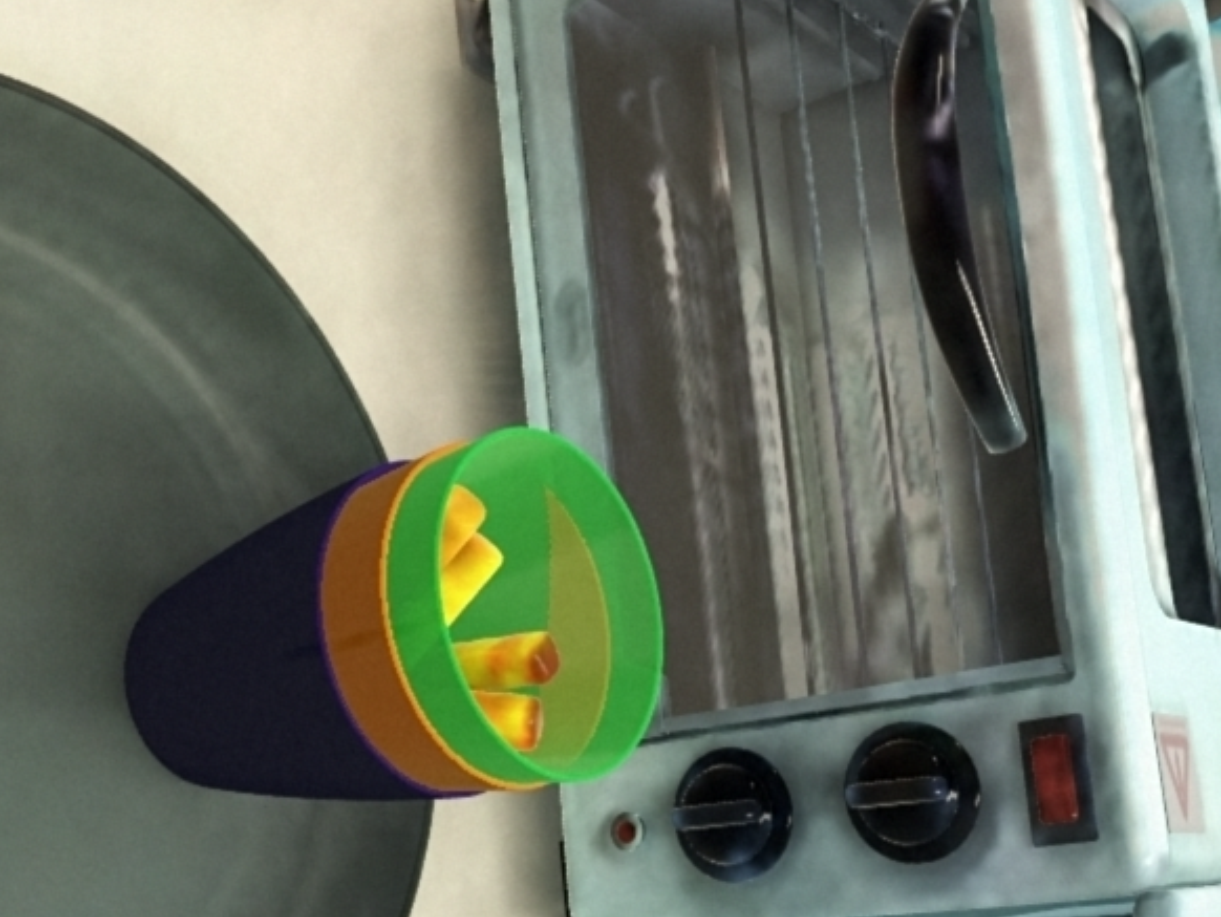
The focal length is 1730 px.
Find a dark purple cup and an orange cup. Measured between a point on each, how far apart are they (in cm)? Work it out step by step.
Dark purple cup: at (242, 624), depth ≈ 37.9 cm
Orange cup: at (349, 611), depth ≈ 35.8 cm
Gap across the image ≈ 2.6 cm
Depth gap = 37.9 − 35.8 = 2.1 cm
Distance = √(gap across the image² + depth gap²) = √(2.6² + 2.1²) = 3.3 cm
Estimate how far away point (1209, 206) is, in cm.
57.8
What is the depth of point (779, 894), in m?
0.474
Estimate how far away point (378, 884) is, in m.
0.449
